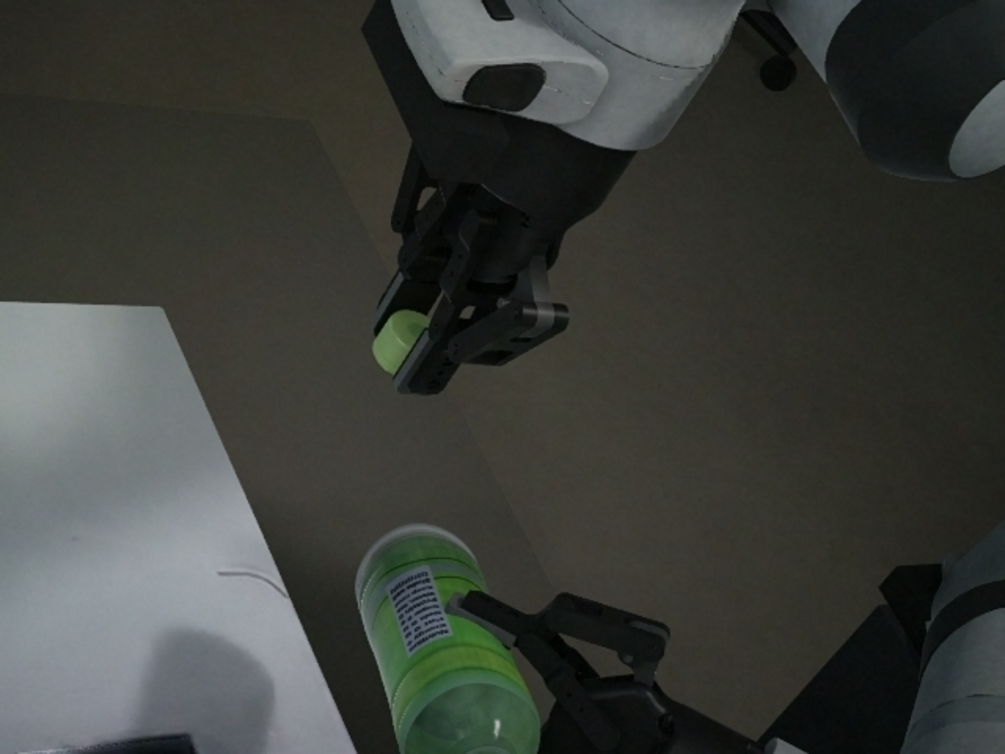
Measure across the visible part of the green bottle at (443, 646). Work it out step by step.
Real span ~ 6.0 cm
Edges: (378, 665), (491, 633)
Span in the image = sqrt((491 - 378)**2 + (665 - 633)**2) = 117 px
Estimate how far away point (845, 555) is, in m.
2.982
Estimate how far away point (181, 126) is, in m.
2.954
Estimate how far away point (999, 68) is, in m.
0.869
